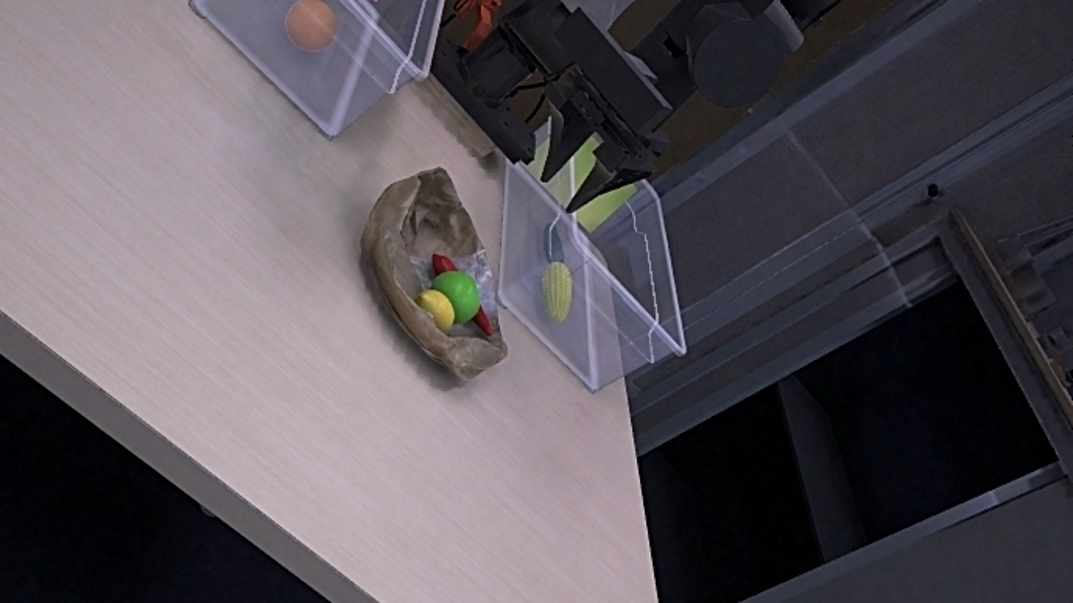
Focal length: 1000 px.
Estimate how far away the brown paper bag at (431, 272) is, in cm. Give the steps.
Actual span ≈ 17.4 cm
Edge pixels: (393, 182), (476, 376)
Span in pixels = √((476 − 393)² + (376 − 182)²) = 211 px
Depth = focal length × actual span / span in pixels = 1000 × 17.4 / 211 = 82.5 cm
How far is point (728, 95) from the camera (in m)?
0.66
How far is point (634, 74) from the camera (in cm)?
65.8
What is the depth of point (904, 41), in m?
2.34
